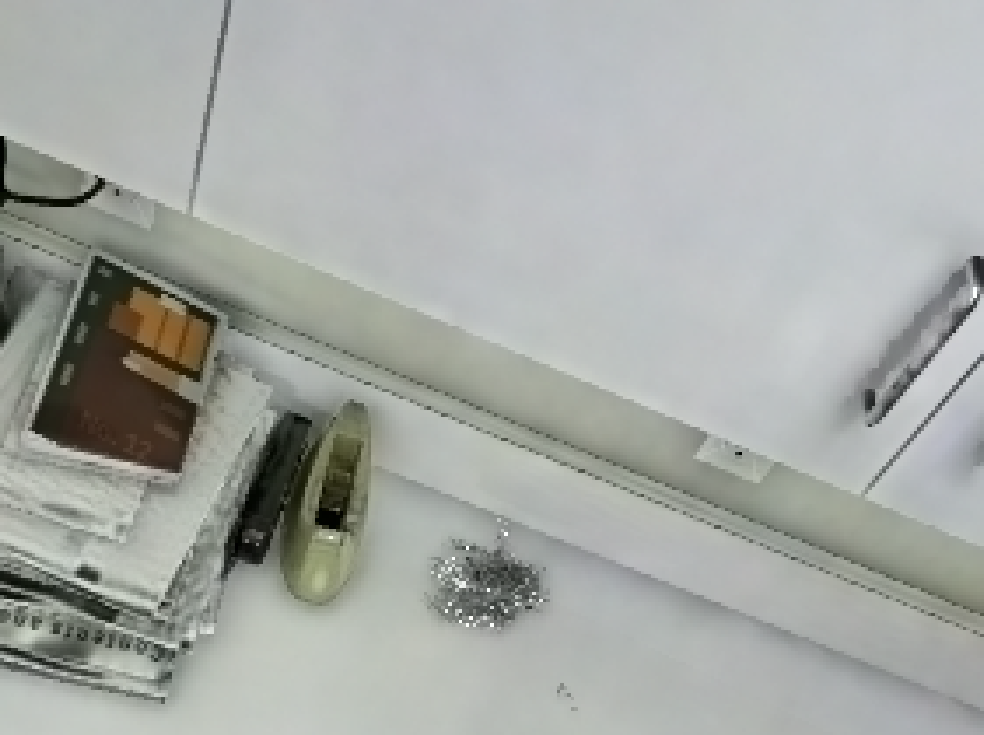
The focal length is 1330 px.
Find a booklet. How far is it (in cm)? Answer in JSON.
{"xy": [106, 397], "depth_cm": 109.4}
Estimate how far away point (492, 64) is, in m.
0.641
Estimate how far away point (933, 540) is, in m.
1.255
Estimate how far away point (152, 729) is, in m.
1.063
